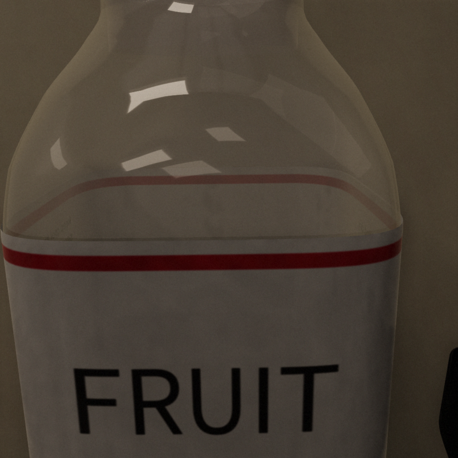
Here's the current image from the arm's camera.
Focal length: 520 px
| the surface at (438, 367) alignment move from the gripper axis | right: 6.3 centimetres, down: 1.8 centimetres |
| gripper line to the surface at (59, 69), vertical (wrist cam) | up: 5.9 centimetres |
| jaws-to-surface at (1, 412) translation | left: 5.7 centimetres, down: 3.2 centimetres, forward: 3.3 centimetres |
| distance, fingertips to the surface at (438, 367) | 7.4 centimetres |
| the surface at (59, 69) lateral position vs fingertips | left: 3.2 centimetres |
